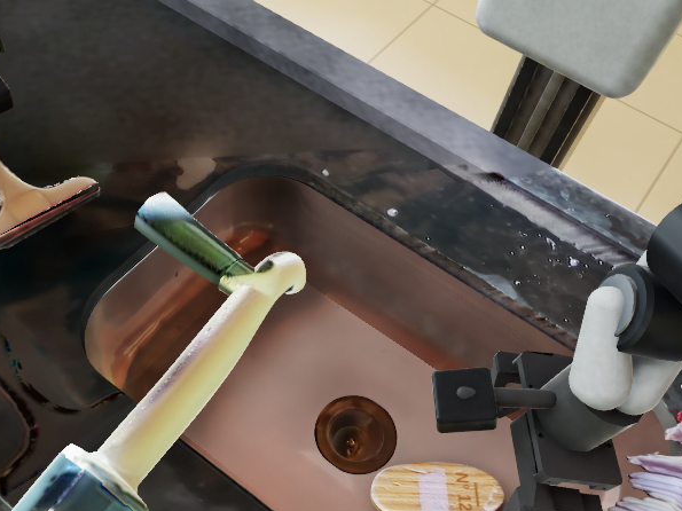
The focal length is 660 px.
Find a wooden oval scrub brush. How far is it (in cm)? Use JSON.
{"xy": [434, 485], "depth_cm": 64.1}
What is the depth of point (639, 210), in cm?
176.7
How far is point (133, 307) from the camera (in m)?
0.676
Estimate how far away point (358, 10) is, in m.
2.089
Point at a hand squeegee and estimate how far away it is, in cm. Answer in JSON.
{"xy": [26, 197], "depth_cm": 57.2}
